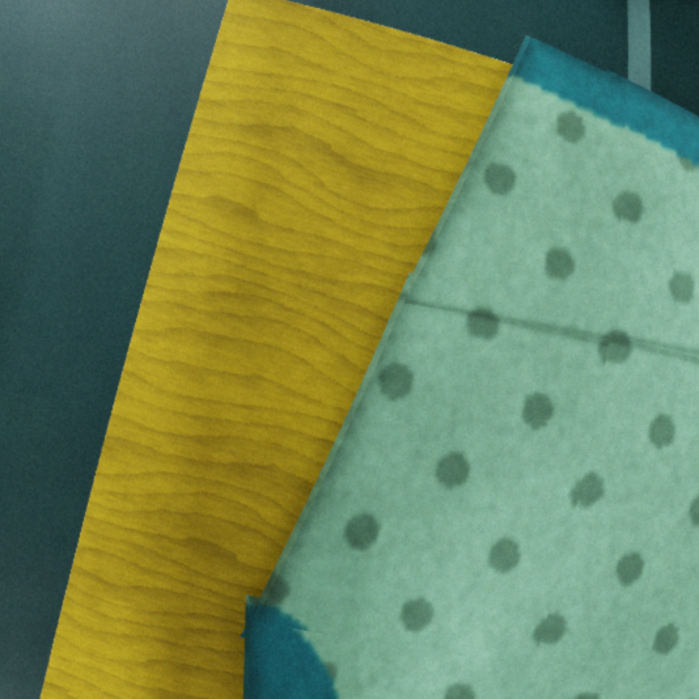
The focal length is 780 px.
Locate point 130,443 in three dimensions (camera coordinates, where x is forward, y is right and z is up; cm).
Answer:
(17.7, -5.1, -2.2)

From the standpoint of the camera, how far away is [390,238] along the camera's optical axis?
0.616ft

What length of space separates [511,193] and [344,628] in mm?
113

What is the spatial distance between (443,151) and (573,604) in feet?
0.390

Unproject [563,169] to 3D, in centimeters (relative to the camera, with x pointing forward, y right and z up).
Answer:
(19.0, 5.5, 4.5)

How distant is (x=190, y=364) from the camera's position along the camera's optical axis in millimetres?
180

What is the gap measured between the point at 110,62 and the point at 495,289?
0.179 metres

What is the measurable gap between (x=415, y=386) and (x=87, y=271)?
0.474 feet

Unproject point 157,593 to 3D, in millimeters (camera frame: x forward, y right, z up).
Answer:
(177, -45, -59)

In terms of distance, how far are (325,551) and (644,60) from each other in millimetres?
249

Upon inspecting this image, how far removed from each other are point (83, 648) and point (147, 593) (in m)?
0.022

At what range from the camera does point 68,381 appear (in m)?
0.267

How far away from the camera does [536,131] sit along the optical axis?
189mm

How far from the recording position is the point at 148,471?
0.583ft

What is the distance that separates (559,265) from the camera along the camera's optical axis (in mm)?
189

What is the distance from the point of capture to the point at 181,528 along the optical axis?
0.586ft

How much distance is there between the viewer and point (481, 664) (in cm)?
18.4

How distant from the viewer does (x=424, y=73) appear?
7.49 inches
